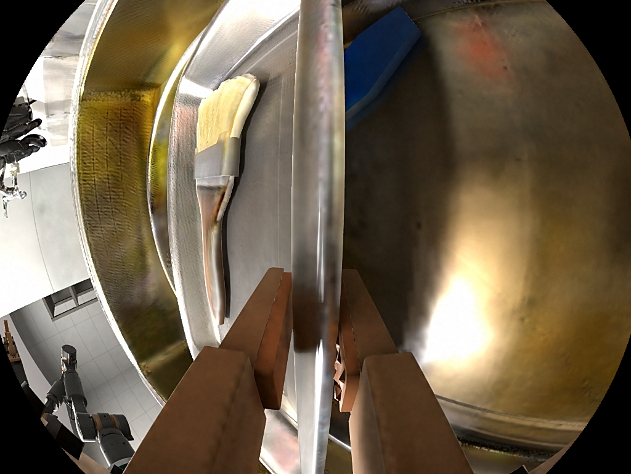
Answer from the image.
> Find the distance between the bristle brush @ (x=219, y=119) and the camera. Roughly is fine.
~12 cm
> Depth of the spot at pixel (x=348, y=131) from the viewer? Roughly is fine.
~10 cm
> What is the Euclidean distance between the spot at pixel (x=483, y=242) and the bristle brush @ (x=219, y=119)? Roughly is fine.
~15 cm
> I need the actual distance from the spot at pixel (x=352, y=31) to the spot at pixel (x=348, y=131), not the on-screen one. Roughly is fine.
~6 cm
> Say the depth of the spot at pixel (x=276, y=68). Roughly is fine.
~9 cm
